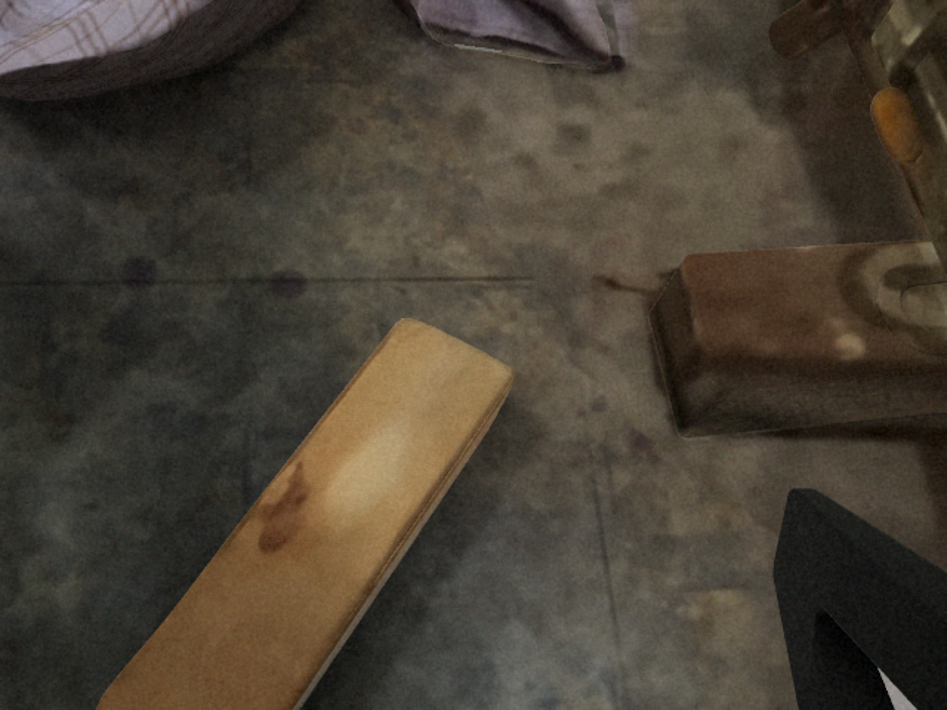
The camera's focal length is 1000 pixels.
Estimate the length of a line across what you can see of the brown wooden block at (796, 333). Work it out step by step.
True size ≈ 8.5 cm
Edge pixels: (789, 247), (805, 425)
Size in the image = √((805 - 789)² + (425 - 247)²) = 179 px
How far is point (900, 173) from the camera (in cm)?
55.9
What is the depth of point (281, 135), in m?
0.51
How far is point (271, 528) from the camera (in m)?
0.36
